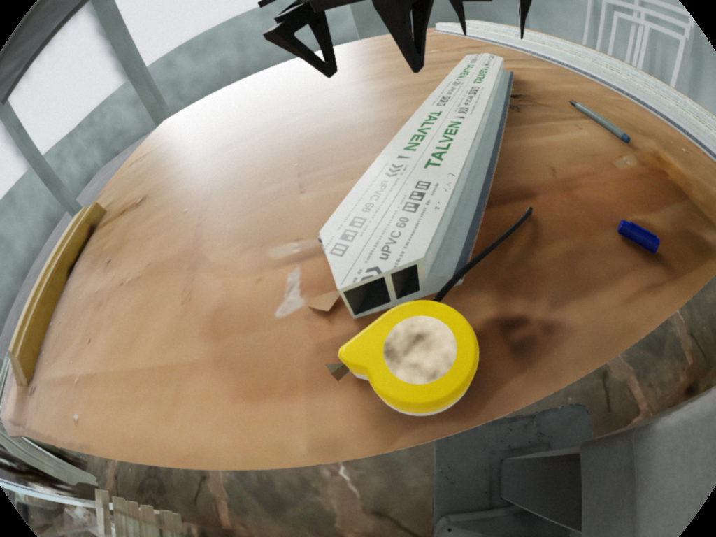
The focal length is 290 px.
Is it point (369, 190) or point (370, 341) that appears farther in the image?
point (369, 190)

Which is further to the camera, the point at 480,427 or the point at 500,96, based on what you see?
the point at 480,427

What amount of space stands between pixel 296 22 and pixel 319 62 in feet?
0.153

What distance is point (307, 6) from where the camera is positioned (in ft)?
0.590

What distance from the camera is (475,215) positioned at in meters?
0.210

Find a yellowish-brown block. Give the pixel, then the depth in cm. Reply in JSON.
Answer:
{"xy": [62, 268], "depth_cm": 37.7}

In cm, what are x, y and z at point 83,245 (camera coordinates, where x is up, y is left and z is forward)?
(5.3, 62.5, 44.4)

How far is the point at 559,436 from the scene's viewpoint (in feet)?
1.940

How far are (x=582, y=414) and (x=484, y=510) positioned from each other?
40.2 centimetres

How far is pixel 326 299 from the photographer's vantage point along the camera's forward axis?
0.675 feet

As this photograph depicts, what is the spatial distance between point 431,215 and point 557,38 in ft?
3.328

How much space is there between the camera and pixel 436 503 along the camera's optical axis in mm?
584

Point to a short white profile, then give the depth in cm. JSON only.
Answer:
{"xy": [420, 174], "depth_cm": 21.5}

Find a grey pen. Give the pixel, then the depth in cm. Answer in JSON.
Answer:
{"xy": [589, 112], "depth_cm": 28.6}

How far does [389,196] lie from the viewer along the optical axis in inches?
8.14

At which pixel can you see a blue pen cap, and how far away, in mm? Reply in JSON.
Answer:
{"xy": [645, 238], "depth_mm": 152}

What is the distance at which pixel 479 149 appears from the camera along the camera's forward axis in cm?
26.1

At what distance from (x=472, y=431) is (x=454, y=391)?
2.463 ft

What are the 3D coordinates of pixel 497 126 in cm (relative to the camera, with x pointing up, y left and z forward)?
(17.1, -16.8, 29.2)

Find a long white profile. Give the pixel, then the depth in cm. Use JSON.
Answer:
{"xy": [554, 51], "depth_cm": 46.6}

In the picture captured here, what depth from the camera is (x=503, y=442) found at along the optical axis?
642mm

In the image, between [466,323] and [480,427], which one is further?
[480,427]
